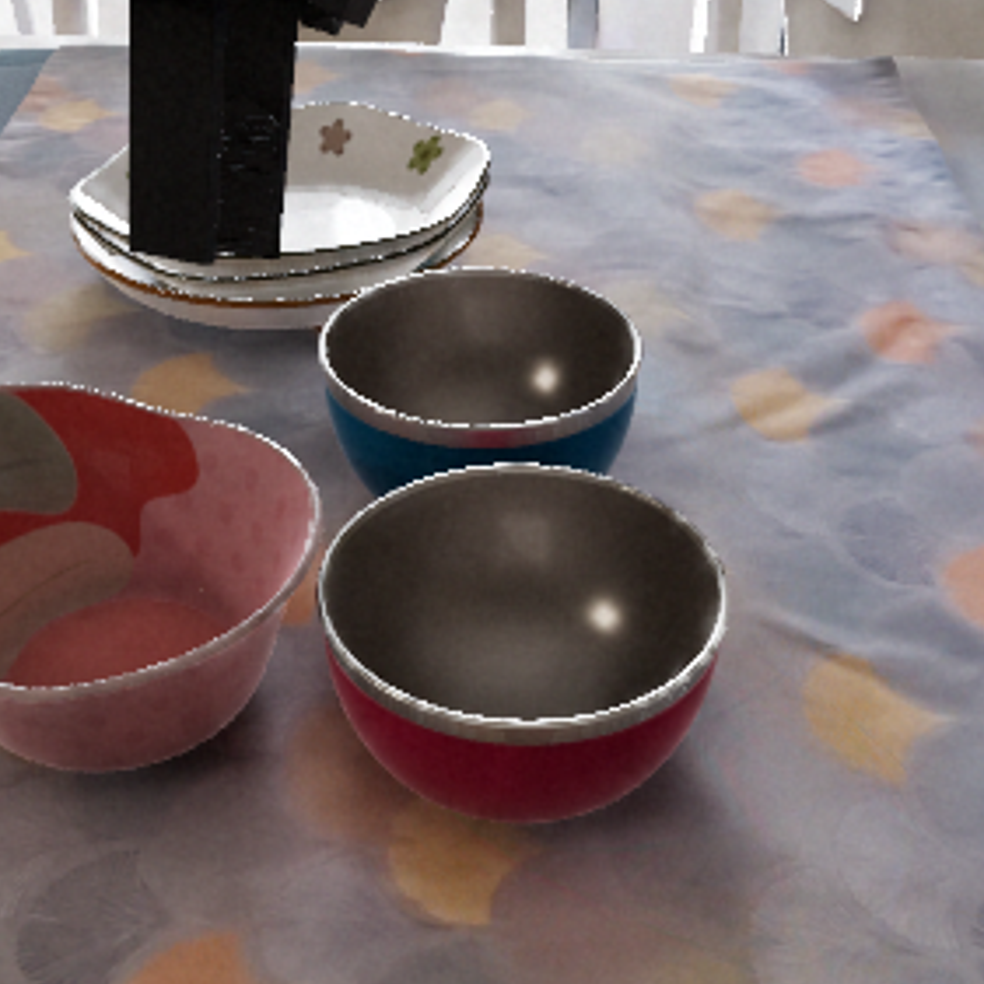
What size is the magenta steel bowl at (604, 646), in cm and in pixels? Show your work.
Actual size ≈ 11.9 cm
Edges: (325, 644), (716, 644)
Size in the image = 716 - 325 = 391 px
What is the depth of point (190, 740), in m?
0.40
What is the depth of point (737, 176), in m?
0.77
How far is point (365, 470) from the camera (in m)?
0.48
